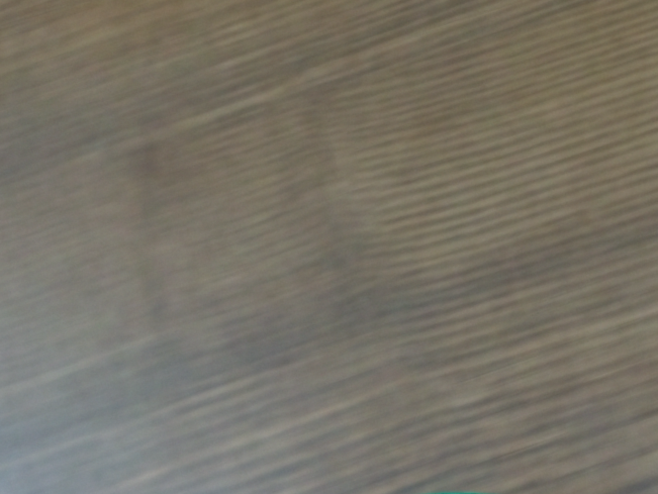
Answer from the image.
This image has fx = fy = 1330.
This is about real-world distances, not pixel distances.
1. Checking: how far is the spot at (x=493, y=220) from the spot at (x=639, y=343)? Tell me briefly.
Looks like 3.6 centimetres.
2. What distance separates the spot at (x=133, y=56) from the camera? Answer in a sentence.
The spot at (x=133, y=56) sits about 27.3 centimetres away.
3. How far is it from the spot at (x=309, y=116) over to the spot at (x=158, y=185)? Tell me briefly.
3.3 centimetres
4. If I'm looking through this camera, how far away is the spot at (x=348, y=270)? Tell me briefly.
Somewhere near 25.8 centimetres.
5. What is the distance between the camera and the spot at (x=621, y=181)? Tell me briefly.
25.9 centimetres or so.
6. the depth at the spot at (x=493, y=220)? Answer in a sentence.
I'd say 25.8 centimetres.
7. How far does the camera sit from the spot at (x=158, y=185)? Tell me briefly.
Close to 26.5 centimetres.
